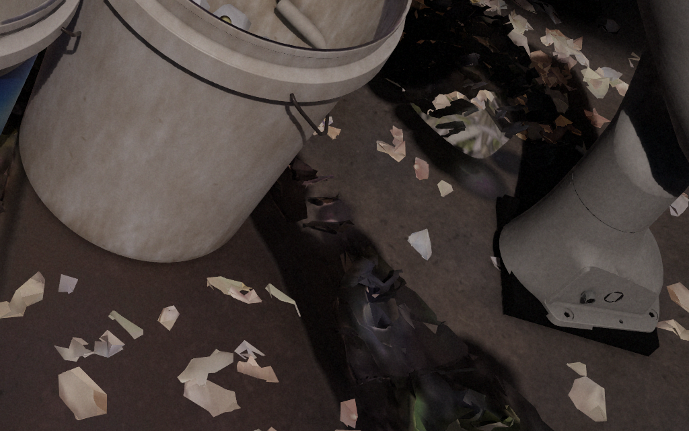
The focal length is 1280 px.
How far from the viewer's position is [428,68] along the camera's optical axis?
169.3cm

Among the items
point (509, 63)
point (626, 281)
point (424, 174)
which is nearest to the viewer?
point (626, 281)

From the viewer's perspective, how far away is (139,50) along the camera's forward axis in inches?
44.22

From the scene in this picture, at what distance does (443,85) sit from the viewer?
1.671 metres

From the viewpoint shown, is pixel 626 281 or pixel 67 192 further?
pixel 626 281

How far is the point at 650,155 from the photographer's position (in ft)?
4.549

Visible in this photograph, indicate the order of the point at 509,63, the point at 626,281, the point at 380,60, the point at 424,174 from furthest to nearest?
1. the point at 509,63
2. the point at 424,174
3. the point at 626,281
4. the point at 380,60

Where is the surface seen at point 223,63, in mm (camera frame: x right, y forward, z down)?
(-102, 1084, -128)

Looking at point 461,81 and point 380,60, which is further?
point 461,81

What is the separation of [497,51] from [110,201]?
2.312ft

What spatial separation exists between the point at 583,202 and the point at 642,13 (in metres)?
0.273

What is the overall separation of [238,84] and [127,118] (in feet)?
0.451

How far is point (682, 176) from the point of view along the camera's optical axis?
1402 mm

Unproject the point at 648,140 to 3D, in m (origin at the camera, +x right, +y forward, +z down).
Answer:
(0.330, 1.390, -0.081)

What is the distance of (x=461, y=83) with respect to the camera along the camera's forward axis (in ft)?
5.515

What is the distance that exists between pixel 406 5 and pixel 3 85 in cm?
37.3

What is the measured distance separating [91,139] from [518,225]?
0.558 meters

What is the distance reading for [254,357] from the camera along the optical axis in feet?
4.343

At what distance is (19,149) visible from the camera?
1.351m

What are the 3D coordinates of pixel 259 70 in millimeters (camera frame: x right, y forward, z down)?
(-73, 1095, -124)

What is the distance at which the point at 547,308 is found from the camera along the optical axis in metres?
1.511

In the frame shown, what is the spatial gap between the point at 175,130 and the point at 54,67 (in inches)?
6.24

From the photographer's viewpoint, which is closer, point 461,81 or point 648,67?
point 648,67
